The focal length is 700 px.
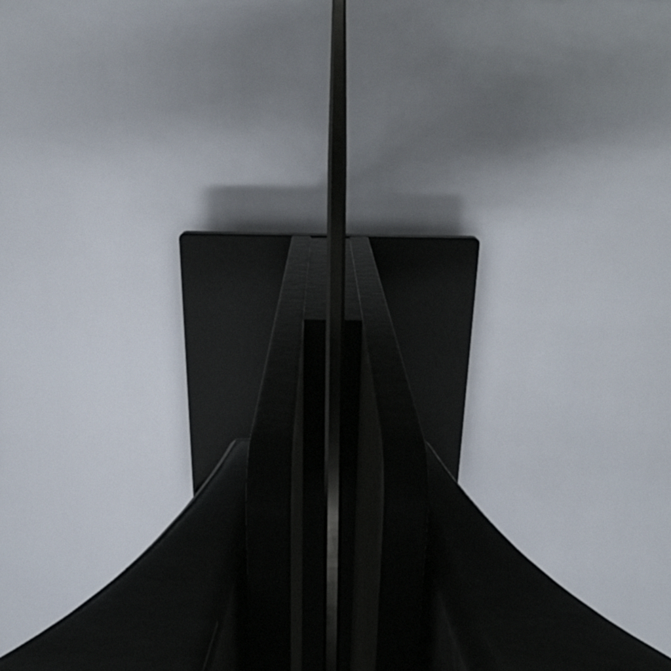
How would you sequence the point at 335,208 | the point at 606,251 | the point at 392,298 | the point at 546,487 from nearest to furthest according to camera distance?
the point at 335,208, the point at 392,298, the point at 606,251, the point at 546,487

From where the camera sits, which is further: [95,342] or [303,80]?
[95,342]

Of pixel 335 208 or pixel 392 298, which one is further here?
pixel 392 298

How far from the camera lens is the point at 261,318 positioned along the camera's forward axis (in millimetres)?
193

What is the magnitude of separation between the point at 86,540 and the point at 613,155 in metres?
0.211

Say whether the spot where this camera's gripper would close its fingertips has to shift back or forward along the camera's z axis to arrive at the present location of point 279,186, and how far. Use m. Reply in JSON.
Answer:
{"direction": "forward", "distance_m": 0.081}

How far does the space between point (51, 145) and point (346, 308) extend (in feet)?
0.397

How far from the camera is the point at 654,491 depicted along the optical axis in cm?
23.8

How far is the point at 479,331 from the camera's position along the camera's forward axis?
0.219 metres

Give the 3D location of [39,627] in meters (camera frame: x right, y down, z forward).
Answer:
(-0.107, 0.106, 0.255)

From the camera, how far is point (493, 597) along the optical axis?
7.6cm

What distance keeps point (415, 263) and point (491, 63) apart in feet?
0.198

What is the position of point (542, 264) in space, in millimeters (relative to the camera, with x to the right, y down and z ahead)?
(63, -22, 213)

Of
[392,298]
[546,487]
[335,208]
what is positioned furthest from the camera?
[546,487]

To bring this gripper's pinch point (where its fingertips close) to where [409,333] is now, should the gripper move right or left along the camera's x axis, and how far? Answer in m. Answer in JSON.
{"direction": "right", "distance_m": 0.021}

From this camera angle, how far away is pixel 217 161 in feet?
0.663

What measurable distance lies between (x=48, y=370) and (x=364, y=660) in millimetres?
157

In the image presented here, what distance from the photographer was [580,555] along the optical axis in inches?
9.71

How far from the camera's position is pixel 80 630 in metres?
0.068

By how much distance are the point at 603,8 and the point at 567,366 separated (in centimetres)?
10.4

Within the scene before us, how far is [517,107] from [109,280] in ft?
0.427

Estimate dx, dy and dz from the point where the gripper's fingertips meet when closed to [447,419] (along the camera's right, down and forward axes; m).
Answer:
(0.033, -0.002, 0.081)

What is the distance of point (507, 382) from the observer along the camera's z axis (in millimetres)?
225

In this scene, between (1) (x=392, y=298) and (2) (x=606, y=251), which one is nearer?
(1) (x=392, y=298)

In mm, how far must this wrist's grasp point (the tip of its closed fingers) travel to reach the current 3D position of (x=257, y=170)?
111

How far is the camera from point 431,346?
0.644 feet

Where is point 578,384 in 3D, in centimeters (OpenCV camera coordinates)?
(7.8, 1.6, 22.5)
